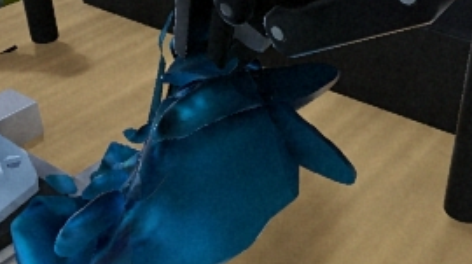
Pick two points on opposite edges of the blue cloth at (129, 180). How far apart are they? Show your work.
True size ≈ 13.6 cm
Edges: (15, 253), (318, 63)
Size in the image = √((318 - 15)² + (253 - 63)²) = 358 px
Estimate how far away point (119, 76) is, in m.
0.662
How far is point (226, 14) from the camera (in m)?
0.191
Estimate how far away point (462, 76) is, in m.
0.551
